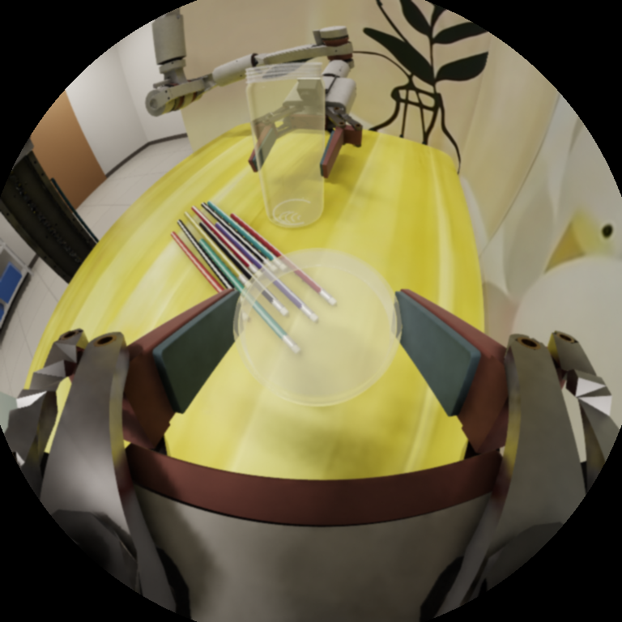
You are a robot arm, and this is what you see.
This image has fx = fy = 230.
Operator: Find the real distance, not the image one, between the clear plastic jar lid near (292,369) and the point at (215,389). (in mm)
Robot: around 123 mm
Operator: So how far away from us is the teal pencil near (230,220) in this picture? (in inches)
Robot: around 10 in
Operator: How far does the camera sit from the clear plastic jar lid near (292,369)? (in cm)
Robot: around 8 cm
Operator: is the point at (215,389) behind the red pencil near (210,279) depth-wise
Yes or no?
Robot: no
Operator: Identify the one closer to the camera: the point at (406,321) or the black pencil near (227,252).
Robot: the point at (406,321)
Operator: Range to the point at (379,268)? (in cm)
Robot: around 23 cm
